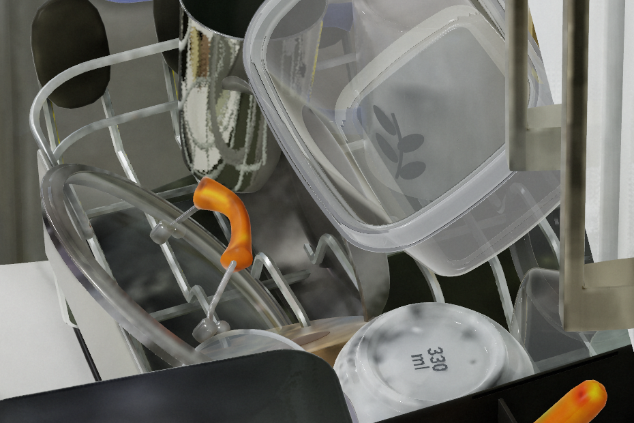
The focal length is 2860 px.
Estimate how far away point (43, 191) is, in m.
1.221
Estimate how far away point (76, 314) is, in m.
1.277
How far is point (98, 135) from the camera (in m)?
1.850
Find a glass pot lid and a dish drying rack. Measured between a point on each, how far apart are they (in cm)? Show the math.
Glass pot lid: at (167, 268), depth ≈ 121.1 cm
Dish drying rack: at (61, 28), depth ≈ 135.4 cm
Offset across the image ≈ 11.3 cm
Depth offset = 135.4 - 121.1 = 14.3 cm
Distance = sqrt(offset across the image^2 + depth offset^2) = sqrt(11.3^2 + 14.3^2) = 18.2 cm
